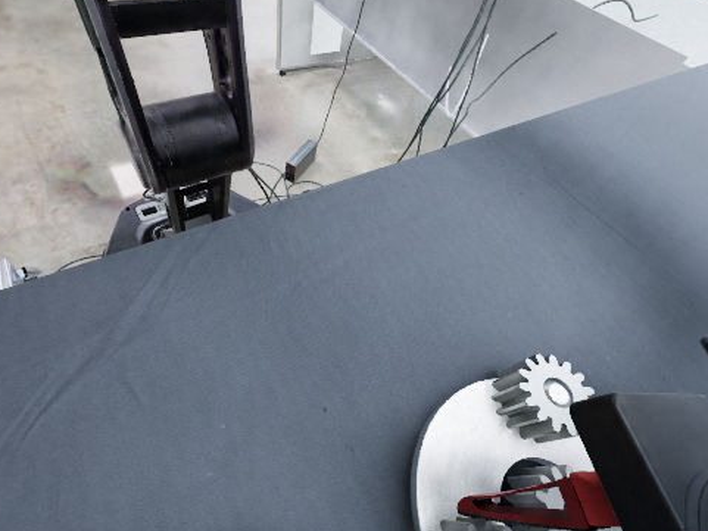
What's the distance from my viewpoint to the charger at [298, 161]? The charger at [298, 161] sits about 153.1 cm away.
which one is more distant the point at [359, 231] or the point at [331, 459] That would be the point at [359, 231].
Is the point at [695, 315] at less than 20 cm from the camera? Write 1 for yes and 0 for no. 0
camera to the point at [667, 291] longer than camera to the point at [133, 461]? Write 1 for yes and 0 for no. 1
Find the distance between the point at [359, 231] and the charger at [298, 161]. Straight line: 136.2 cm.
